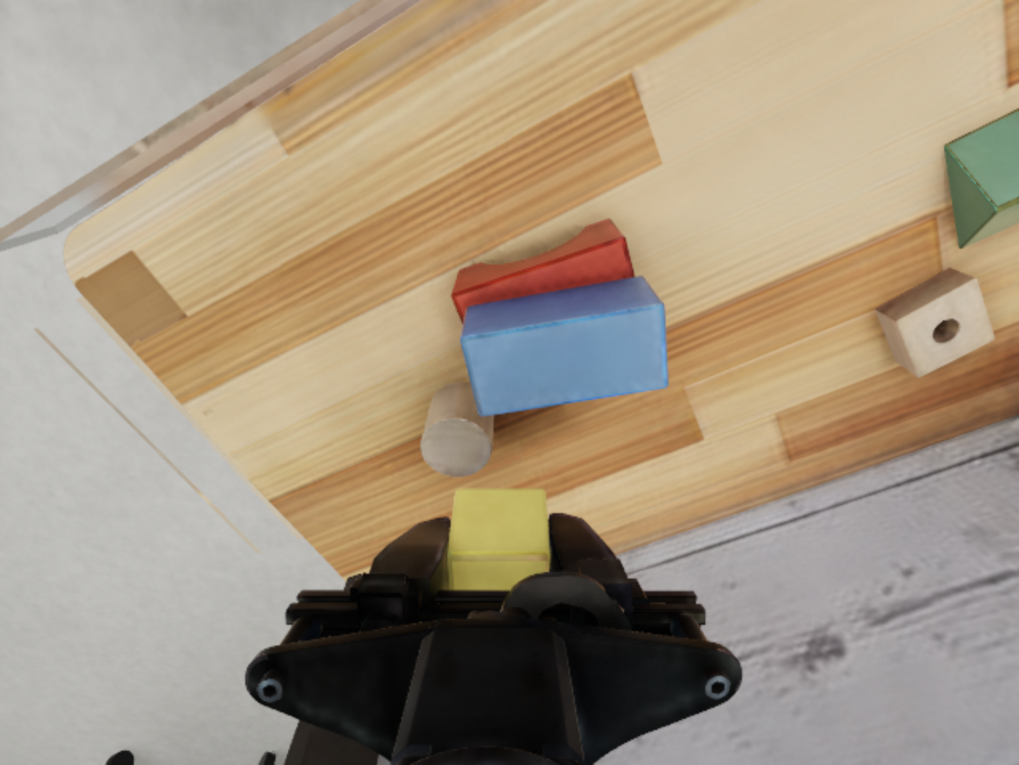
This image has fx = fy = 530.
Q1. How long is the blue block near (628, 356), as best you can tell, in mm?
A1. About 59 millimetres

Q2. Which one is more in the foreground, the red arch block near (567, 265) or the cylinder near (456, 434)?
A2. The red arch block

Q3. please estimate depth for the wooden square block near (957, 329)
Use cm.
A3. About 20.3 centimetres

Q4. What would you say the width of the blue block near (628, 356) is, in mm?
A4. About 37 millimetres

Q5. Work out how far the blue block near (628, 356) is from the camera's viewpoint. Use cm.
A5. About 15.9 centimetres

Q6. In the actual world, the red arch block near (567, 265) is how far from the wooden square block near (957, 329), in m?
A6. About 0.155 metres

